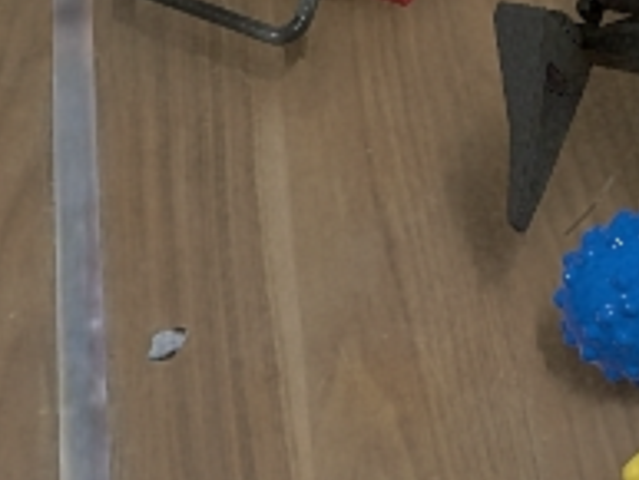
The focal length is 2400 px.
1. What's the camera depth reading for the blue spiky ball @ [630, 292]? Tell me briefly.
That's 82.7 cm.
2. What's the camera depth reading for the spot at pixel [67, 41]? Tell me briefly.
That's 105.9 cm.
3. What's the camera depth reading for the spot at pixel [137, 385]? Tell me briefly.
That's 89.1 cm.
4. What's the camera depth reading for the spot at pixel [11, 160]? Tell me briefly.
That's 100.0 cm.
5. What's the camera depth reading for the spot at pixel [345, 34]? Tell me briefly.
That's 103.9 cm.
6. What's the camera depth reading for the spot at pixel [38, 190]? Tell me briefly.
That's 98.4 cm.
